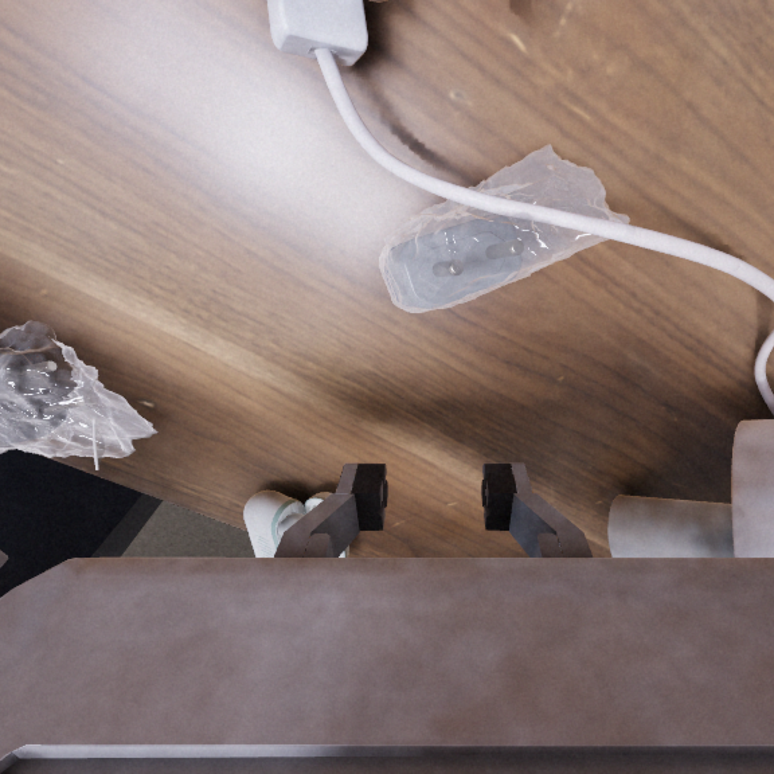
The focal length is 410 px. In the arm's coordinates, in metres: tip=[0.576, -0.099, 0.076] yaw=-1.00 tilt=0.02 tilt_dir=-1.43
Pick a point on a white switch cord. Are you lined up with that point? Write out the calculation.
White switch cord: pixel (304, 26)
Spot straight below the gripper: (433, 392)
Error right in the image ≈ -0.032 m
Error up in the image ≈ 0.133 m
Image right, in the arm's axes = (cos(yaw), sin(yaw)) = (cos(-1.00), sin(-1.00)) = (0.540, -0.841)
Image up, in the arm's axes = (-sin(yaw), cos(yaw)) = (0.841, 0.540)
Move = error right · image right + error up · image up = -0.032 · (0.540, -0.841) + 0.133 · (0.841, 0.540) = (0.095, 0.099) m
Target = tip + move = (0.576, -0.099) + (0.095, 0.099) = (0.671, 0.000) m
Length of the move = √(0.095² + 0.099²) = 0.137 m
Lined up (within 0.02 m)? 0.137 ≥ 0.02, so no
